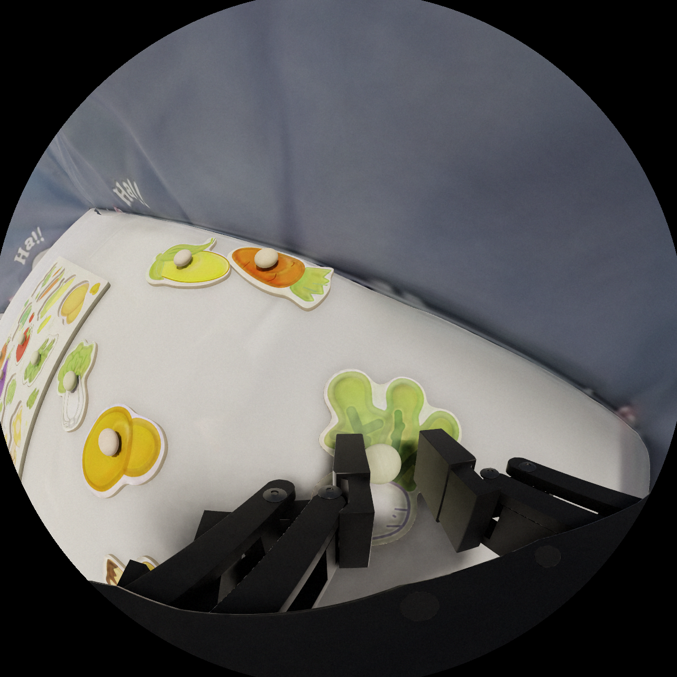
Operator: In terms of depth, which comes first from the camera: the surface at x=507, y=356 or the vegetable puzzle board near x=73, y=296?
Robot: The surface at x=507, y=356.
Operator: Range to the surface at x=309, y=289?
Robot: 117 mm.
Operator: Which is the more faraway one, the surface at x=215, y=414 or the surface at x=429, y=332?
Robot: The surface at x=429, y=332.
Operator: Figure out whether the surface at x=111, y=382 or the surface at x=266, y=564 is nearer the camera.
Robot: The surface at x=266, y=564.
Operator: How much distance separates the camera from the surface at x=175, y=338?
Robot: 106 mm.
